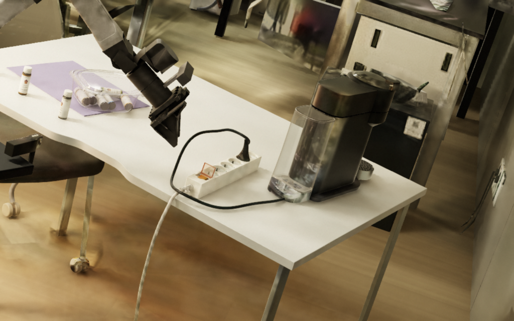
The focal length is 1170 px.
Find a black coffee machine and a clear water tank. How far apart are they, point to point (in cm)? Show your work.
Black coffee machine: at (356, 119), depth ≈ 302.5 cm
Clear water tank: at (301, 161), depth ≈ 293.3 cm
Offset across the image ≈ 18.4 cm
Depth offset = 302.5 - 293.3 = 9.2 cm
Straight-line distance = sqrt(offset across the image^2 + depth offset^2) = sqrt(18.4^2 + 9.2^2) = 20.6 cm
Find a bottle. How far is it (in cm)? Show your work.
Position in the image: (23, 83)
Edges: (22, 95), (27, 73)
Size in the image = sqrt((27 - 22)^2 + (95 - 73)^2) = 23 px
Physical size ≈ 6.4 cm
Distance = focal length * physical size / size in the image = 1170 * 6.4 / 23 = 325.6 cm
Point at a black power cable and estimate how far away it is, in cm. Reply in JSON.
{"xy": [240, 206], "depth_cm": 284.6}
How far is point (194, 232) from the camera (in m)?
4.366
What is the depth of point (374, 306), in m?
4.237
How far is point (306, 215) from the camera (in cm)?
293.1
